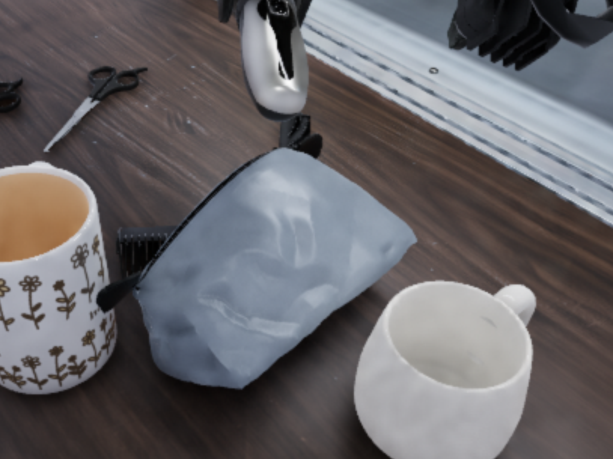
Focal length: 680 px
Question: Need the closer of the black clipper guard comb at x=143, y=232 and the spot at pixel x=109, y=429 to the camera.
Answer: the spot at pixel x=109, y=429

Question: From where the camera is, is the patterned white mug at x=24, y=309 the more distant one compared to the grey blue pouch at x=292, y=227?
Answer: no

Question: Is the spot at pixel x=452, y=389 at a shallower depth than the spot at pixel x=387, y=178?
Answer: yes

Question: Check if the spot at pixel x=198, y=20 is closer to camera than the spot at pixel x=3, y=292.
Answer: no

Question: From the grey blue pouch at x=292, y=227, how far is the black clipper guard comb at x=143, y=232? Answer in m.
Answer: approx. 0.14 metres

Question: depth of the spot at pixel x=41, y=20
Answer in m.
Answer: approx. 0.78 metres

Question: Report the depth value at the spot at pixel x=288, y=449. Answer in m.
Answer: approx. 0.39 metres

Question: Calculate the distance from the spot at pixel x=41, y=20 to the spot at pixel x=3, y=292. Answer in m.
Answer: approx. 0.55 metres

